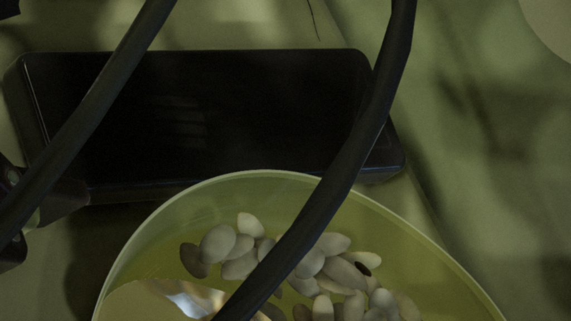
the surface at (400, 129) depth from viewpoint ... 66.1 cm
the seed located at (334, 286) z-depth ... 58.9 cm
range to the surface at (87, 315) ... 54.1 cm
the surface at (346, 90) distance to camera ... 62.6 cm
